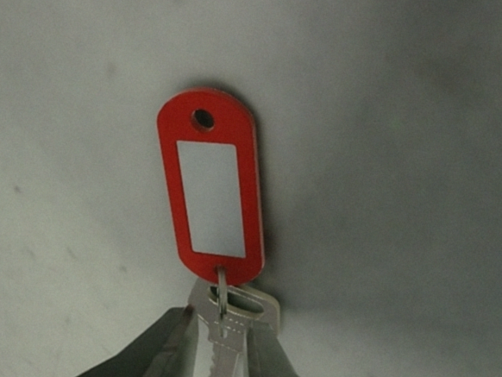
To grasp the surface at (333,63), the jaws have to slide right.
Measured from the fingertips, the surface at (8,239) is 9.6 cm away.
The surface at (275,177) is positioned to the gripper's right.
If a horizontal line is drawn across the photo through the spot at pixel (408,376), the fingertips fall above it.
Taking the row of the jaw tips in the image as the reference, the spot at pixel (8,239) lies above it.
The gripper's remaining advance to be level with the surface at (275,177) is 1.9 cm.
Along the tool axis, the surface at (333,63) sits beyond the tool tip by 1.9 cm.
